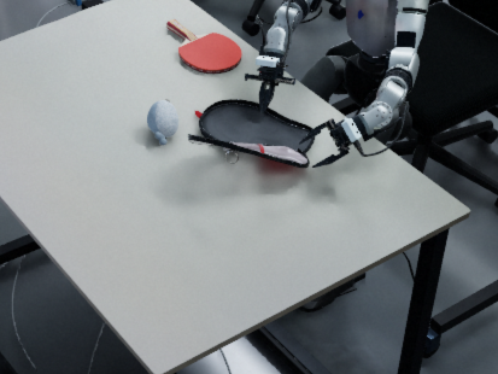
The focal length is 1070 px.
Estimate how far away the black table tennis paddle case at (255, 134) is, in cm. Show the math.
Physical span: about 27.1 cm
Edges: (199, 123), (310, 146)
Span in pixels = sqrt((310 - 199)^2 + (146 - 123)^2) = 113 px
Distance from the camera = focal length * physical span / span in pixels = 1070 * 27.1 / 113 = 256.6 cm
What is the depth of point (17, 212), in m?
2.357
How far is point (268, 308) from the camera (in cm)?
212.7
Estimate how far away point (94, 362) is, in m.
3.056
